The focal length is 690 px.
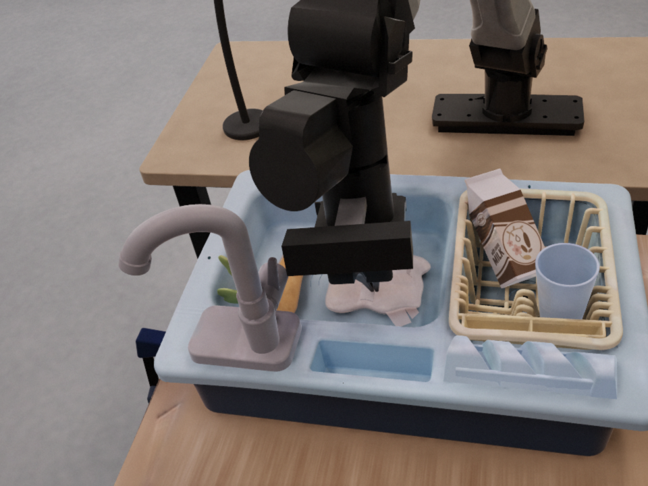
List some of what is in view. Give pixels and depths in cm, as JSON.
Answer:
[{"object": "gray toy faucet spout", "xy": [238, 246], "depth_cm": 47.2}, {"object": "blue cup", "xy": [561, 300], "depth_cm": 53.9}, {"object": "yellow dish rack", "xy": [586, 333], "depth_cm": 55.4}]

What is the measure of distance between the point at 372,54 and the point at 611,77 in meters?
0.671

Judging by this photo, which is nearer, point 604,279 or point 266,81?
point 604,279

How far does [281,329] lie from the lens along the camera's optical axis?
0.563m

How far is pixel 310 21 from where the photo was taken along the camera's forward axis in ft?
1.568

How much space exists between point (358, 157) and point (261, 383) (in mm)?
192

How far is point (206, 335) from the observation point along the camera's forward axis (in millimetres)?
568

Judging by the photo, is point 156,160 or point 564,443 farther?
point 156,160

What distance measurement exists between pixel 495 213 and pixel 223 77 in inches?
25.60

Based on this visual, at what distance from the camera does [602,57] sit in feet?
3.426

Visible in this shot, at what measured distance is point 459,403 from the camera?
510 millimetres

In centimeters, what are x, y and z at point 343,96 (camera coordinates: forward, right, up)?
(47.1, 1.4, 10.0)

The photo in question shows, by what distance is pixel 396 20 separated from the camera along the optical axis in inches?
18.43

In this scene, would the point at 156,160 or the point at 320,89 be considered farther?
the point at 156,160

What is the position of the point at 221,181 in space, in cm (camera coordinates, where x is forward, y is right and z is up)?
(94.5, -13.9, 8.3)

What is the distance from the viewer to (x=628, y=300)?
1.826 feet

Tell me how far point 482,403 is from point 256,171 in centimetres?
23.6

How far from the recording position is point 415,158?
91.3 cm
